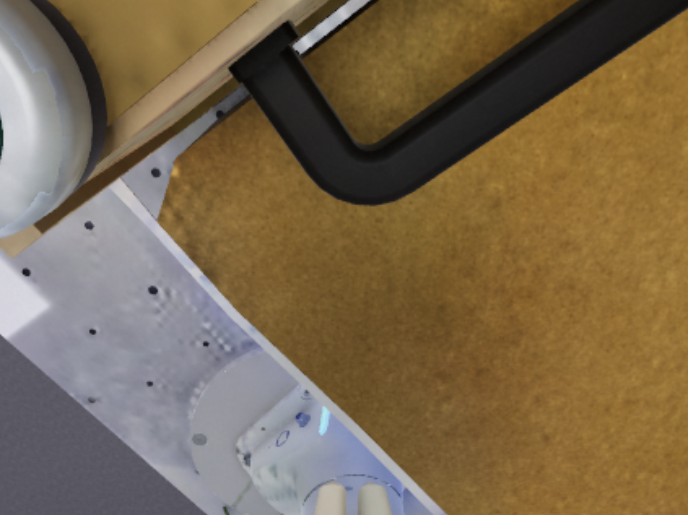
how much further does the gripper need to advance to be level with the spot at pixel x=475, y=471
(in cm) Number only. 23.2
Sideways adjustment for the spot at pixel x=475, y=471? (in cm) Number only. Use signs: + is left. -12.7
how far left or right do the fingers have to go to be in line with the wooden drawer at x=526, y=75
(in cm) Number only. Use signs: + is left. -7.2
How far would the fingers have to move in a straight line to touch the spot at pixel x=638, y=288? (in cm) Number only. 40.2
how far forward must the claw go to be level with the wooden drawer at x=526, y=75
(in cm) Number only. 16.5
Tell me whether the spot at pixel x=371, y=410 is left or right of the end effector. right
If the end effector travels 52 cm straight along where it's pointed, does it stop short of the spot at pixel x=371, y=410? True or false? false
